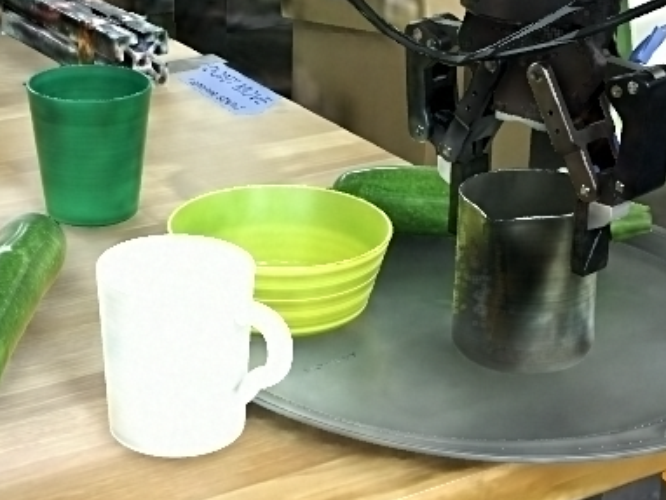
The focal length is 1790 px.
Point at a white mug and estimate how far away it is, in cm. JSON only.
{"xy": [166, 370], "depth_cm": 80.0}
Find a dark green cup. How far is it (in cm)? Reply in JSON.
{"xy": [79, 147], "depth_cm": 105.1}
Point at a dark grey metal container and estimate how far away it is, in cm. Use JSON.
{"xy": [504, 232], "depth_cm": 82.6}
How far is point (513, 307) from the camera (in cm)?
84.3
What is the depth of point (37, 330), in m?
0.943
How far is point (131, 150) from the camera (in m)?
1.067
